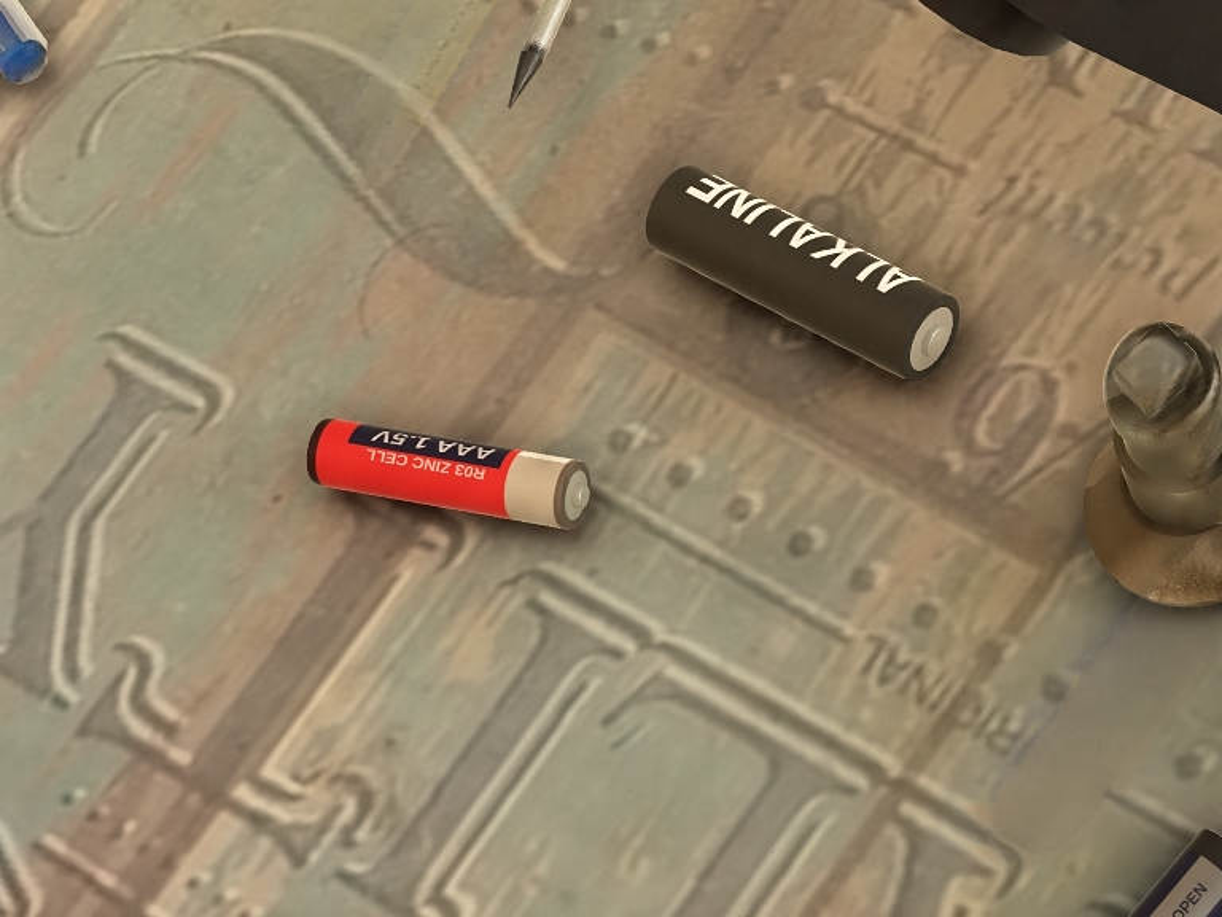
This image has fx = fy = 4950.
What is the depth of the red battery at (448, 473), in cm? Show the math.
True size ≈ 1.0 cm
Edge pixels: (443, 507), (454, 439)
Size in the image = √((454 − 443)² + (507 − 439)²) = 69 px
Depth = focal length × true size ÷ size in the image = 4950 × 1.0 ÷ 69 = 71.7 cm
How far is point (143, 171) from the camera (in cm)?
78.3
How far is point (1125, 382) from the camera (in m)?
0.66
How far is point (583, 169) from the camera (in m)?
0.76
